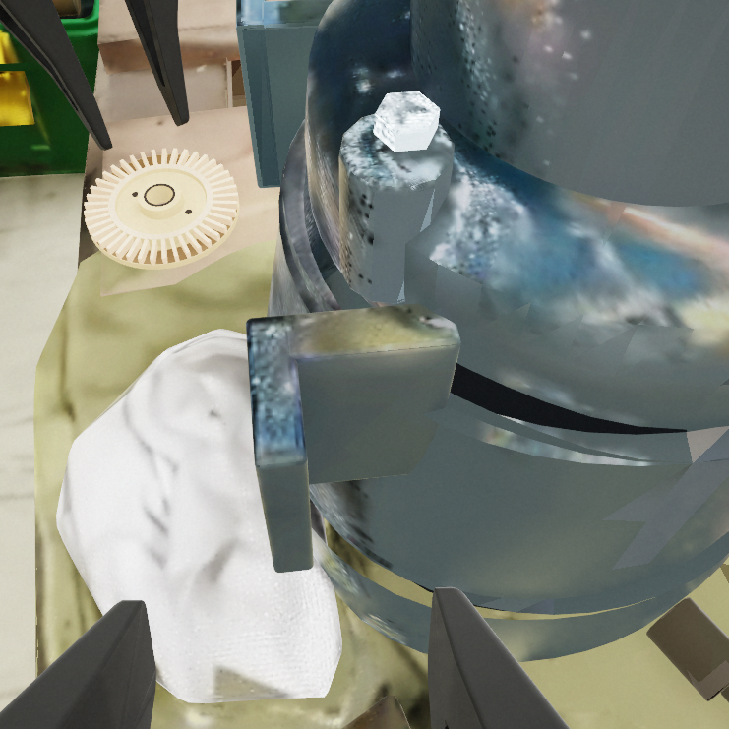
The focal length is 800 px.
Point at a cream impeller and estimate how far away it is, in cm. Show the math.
Location: (190, 234)
Edges: (85, 224), (237, 193)
Apparent span = sqrt((237 - 85)**2 + (224 - 193)**2) = 155 px
Real span ~ 6.0 cm
Distance from the camera = focal length * real span / apparent span = 800 * 6.0 / 155 = 31.0 cm
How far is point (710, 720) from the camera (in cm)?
21.3
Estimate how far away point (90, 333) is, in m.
0.29
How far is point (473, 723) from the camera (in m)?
0.07
